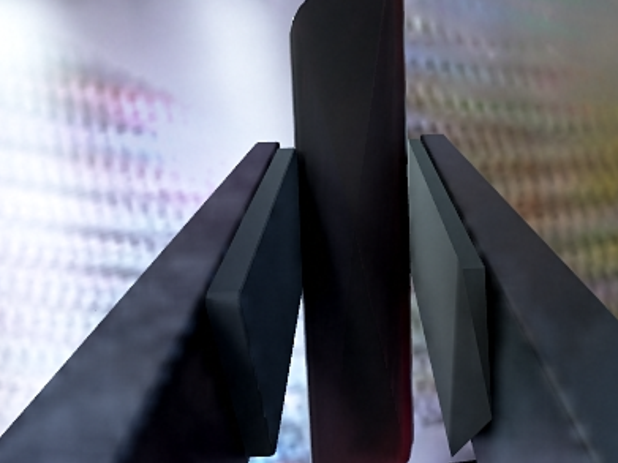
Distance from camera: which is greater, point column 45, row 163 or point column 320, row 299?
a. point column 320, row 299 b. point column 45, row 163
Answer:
b
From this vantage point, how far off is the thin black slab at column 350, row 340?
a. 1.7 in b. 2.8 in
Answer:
b
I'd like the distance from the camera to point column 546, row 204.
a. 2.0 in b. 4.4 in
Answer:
b
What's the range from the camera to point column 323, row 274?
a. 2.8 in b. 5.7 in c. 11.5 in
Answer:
a
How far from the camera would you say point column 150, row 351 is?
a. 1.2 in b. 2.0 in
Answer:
a
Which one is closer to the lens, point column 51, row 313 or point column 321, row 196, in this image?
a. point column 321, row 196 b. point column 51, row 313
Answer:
a
